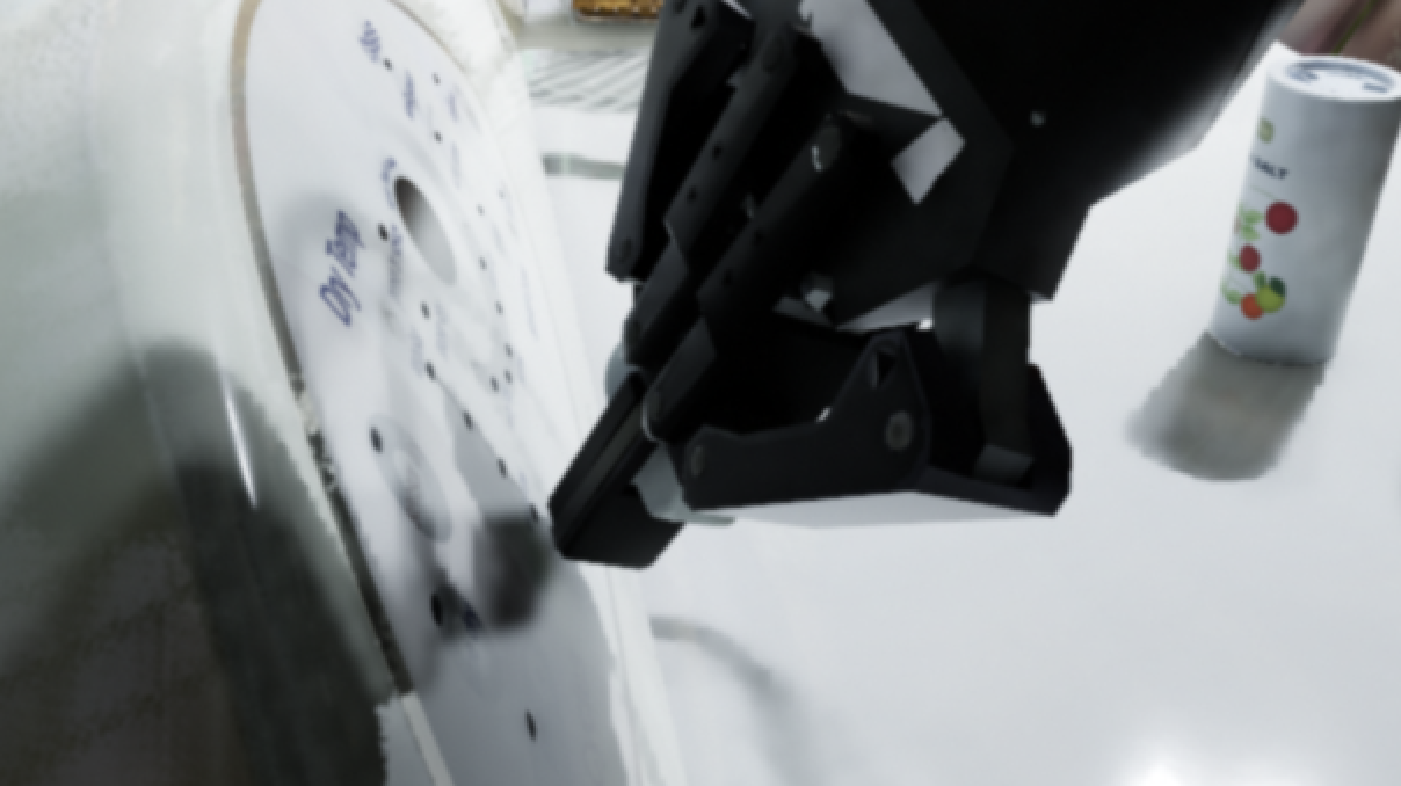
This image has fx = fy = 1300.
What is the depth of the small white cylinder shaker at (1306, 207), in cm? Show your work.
True size ≈ 9.8 cm
Endpoints: (1268, 363), (1344, 58)
Size in pixels = √((1344 - 1268)² + (363 - 58)²) = 314 px
Depth = focal length × true size / size in pixels = 1300 × 9.8 / 314 = 40.6 cm
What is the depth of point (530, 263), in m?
0.393
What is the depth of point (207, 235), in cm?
17.9
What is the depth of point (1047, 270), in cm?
17.6
